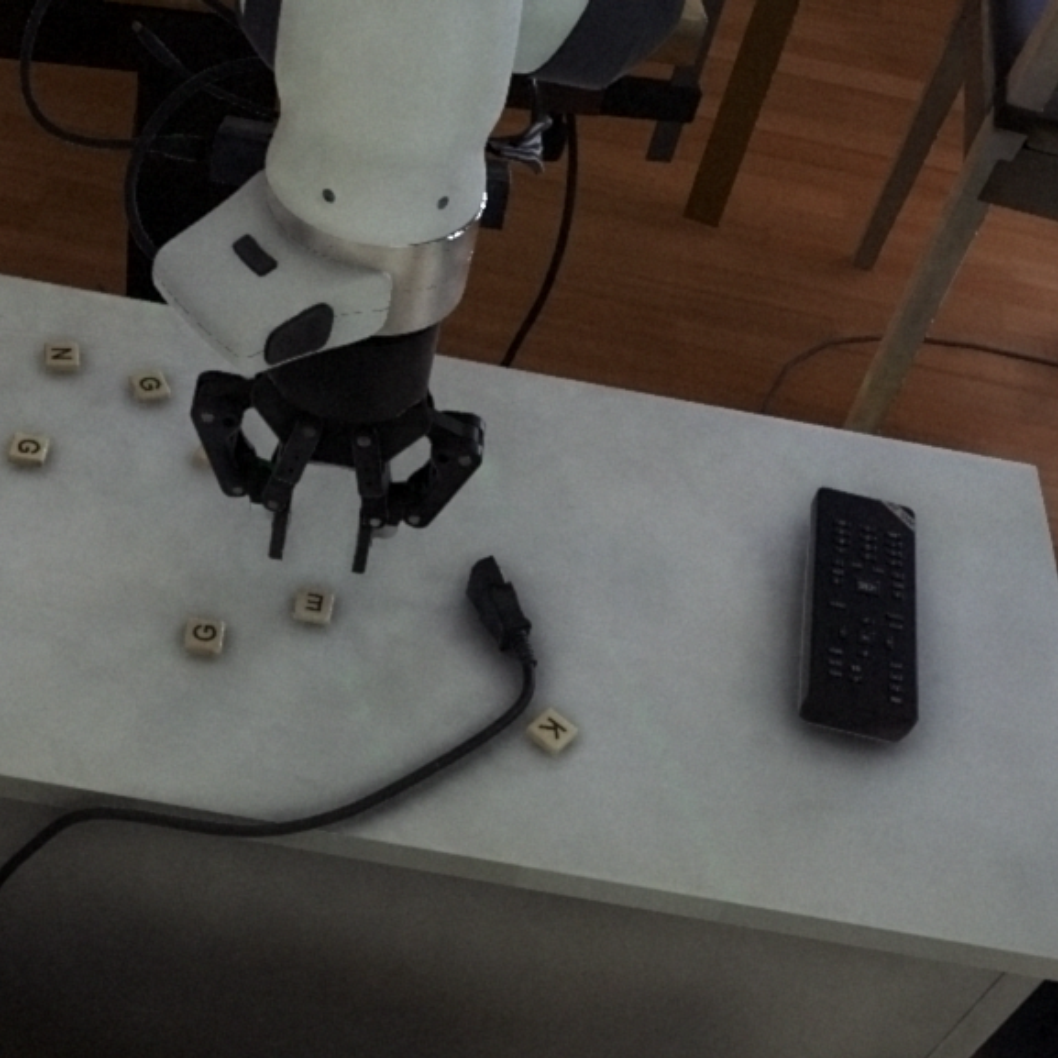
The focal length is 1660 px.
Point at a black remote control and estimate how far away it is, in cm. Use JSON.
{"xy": [871, 556], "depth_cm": 90.5}
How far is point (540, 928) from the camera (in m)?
0.839
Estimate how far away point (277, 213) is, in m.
0.653
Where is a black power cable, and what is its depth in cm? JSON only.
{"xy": [481, 585], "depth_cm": 86.3}
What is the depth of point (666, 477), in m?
0.962
